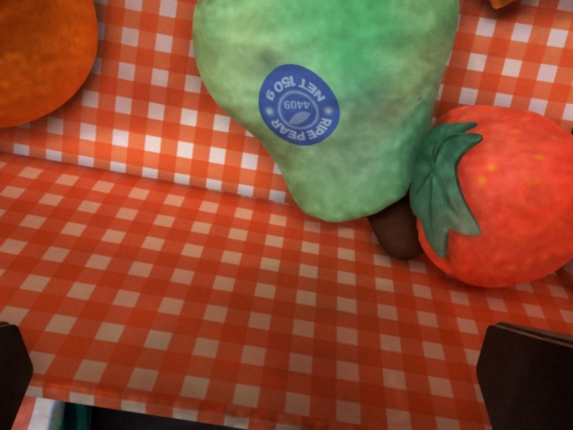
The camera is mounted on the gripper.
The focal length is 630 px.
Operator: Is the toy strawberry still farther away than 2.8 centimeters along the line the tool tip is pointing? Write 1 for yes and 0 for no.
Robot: 1
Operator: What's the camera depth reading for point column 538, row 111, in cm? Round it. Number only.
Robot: 19
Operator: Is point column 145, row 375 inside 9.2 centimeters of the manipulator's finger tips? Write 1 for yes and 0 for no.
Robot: 1
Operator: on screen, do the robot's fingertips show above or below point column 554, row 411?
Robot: above
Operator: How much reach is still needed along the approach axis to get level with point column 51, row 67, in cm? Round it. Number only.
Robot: 9
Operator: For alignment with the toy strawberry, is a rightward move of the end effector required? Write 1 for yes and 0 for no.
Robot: 1
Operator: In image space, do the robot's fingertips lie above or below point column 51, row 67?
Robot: below
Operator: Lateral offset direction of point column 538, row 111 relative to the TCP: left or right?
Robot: right
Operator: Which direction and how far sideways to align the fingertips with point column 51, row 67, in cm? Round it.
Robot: 6 to the left
